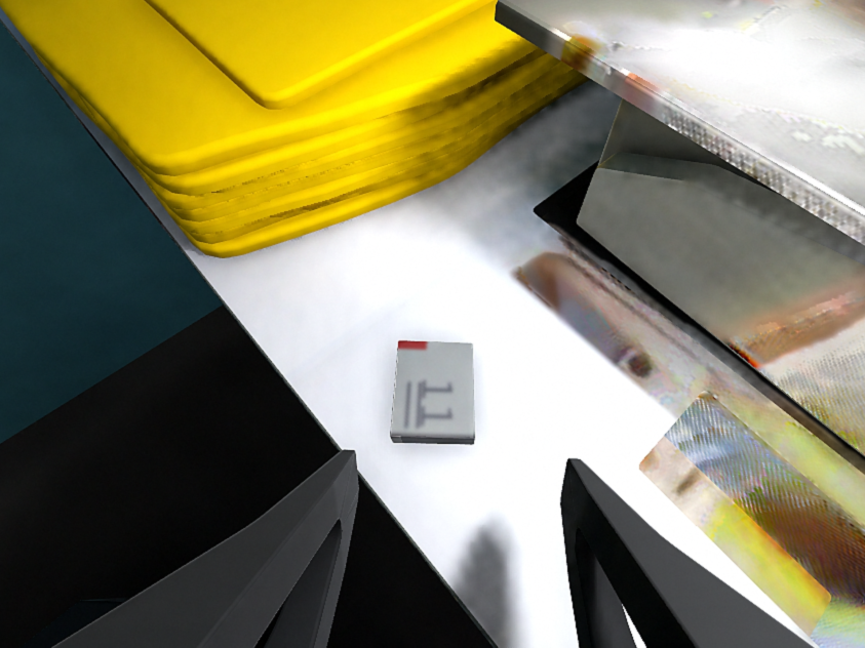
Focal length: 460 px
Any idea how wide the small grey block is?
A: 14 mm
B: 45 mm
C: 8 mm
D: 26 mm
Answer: D
